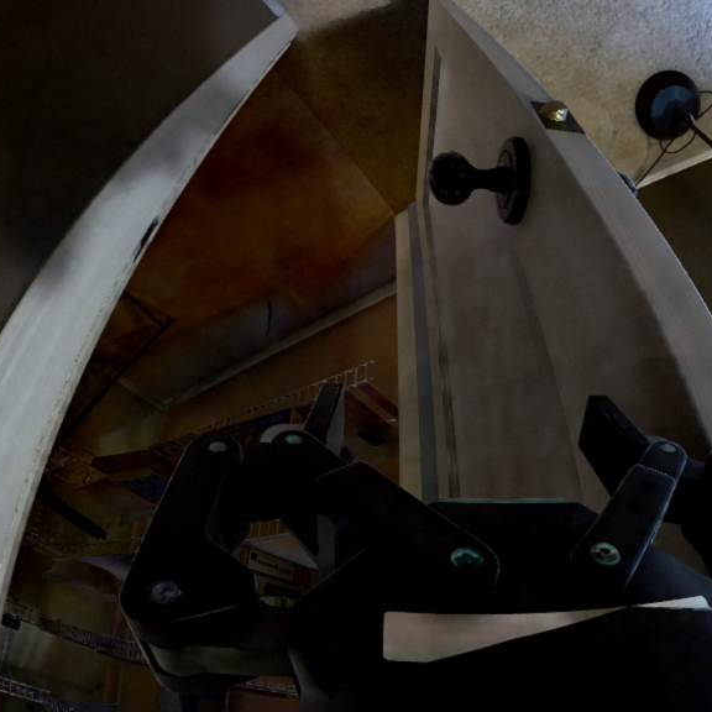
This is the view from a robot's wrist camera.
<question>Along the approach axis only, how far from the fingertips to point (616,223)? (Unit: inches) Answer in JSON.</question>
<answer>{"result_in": 2.2}</answer>
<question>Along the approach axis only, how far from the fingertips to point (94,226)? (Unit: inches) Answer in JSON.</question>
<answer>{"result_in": 6.2}</answer>
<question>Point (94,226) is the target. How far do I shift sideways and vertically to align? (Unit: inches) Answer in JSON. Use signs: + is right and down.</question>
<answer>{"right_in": -10.3, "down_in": -2.4}</answer>
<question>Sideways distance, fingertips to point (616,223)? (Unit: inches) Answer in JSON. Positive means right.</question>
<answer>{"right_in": 3.1}</answer>
